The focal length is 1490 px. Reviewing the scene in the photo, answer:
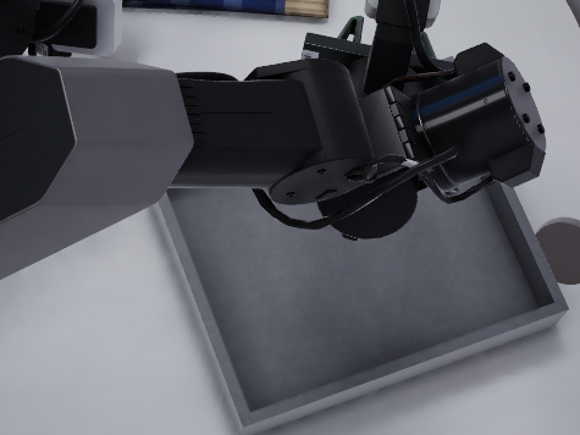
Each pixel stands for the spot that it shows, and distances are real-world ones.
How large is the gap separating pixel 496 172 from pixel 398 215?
6.1 cm

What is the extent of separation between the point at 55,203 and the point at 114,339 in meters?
0.402

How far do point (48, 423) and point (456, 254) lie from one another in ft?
1.044

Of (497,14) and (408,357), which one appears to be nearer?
(408,357)

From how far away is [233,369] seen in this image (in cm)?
105.1

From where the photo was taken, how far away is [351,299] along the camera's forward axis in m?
1.076

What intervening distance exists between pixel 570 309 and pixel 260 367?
0.233 meters

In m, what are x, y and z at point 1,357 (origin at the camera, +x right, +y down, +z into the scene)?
(-0.203, 0.098, 1.046)

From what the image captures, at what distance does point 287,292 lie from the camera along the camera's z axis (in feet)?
3.524

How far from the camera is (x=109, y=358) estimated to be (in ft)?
3.450

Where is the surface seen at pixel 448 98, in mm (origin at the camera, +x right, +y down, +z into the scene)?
(86, -65, 806)

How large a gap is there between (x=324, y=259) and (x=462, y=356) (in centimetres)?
12.2

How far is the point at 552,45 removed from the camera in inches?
45.92

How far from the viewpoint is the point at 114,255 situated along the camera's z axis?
1078 mm

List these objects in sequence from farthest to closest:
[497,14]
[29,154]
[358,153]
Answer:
[497,14]
[358,153]
[29,154]

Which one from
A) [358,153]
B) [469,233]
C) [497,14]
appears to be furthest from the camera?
[497,14]

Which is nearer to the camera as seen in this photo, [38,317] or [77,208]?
[77,208]

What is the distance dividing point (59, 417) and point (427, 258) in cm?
28.9

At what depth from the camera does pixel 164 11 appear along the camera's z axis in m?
1.151

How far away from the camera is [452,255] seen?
1094 millimetres

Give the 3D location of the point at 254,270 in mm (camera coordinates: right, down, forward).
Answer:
(-26, 39, 1078)

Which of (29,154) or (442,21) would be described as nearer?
(29,154)

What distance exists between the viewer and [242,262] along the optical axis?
1.080 meters
